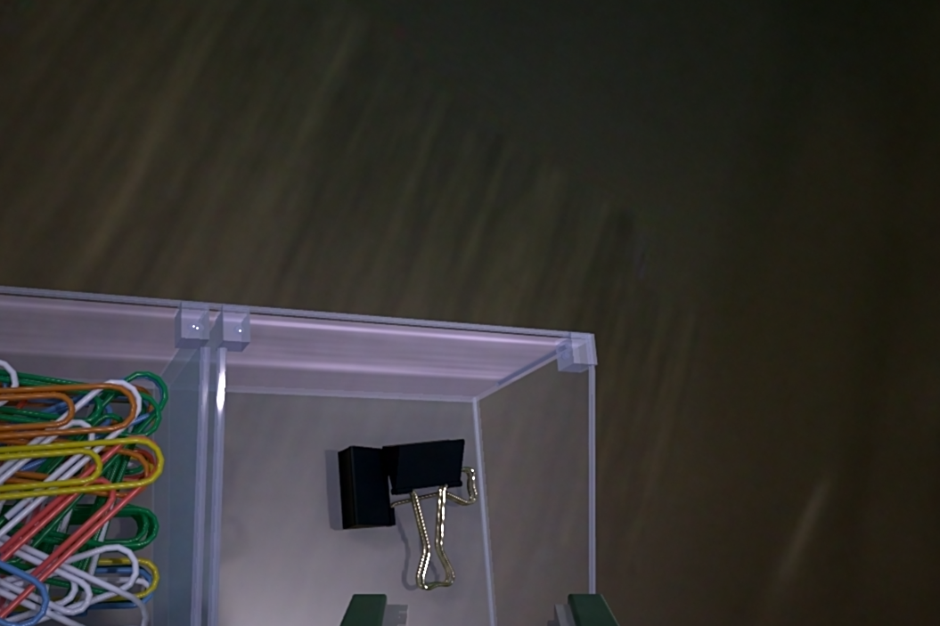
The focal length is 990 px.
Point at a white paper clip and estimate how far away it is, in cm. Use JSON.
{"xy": [51, 605], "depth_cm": 18.5}
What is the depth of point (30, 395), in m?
0.19
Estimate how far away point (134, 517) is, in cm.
21.7
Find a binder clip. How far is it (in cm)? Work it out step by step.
Position in the image: (407, 464)
Endpoints: (423, 441), (438, 586)
Size in pixels = √((438 - 423)² + (586 - 441)²) = 146 px
Physical size ≈ 3.7 cm
Depth = focal length × physical size / size in pixels = 990 × 3.7 / 146 = 25.1 cm
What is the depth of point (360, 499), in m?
0.23
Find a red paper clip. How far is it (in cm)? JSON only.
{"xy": [20, 532], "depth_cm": 18.5}
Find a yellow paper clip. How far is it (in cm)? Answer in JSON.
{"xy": [23, 494], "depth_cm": 18.5}
